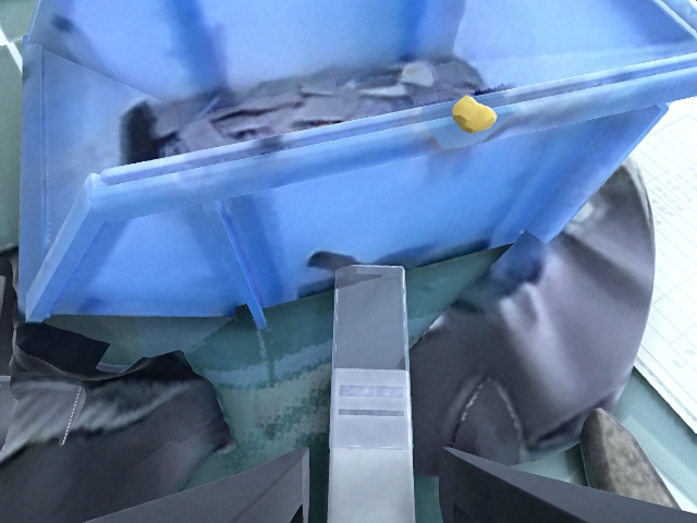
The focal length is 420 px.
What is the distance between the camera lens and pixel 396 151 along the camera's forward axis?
8.3 centimetres

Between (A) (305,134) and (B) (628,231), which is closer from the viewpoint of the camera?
(A) (305,134)

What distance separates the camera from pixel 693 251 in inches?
6.04

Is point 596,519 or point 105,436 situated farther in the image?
point 105,436

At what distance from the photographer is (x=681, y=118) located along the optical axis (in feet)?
0.61

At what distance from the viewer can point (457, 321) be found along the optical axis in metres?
0.14

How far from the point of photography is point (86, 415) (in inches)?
4.58

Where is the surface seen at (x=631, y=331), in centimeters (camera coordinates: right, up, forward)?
(8.2, -2.0, 12.3)

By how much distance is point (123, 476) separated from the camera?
0.11 meters

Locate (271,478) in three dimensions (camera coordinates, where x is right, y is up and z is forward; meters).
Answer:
(-0.012, -0.035, 0.068)

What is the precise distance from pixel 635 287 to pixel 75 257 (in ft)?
0.48

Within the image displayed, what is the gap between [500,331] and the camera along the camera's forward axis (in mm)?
131

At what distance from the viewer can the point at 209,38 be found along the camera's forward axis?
16.0cm

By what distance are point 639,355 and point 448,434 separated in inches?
2.69

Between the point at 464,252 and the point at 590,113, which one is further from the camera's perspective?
the point at 464,252

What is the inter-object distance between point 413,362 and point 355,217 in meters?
0.05

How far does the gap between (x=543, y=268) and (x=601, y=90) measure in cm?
6.6
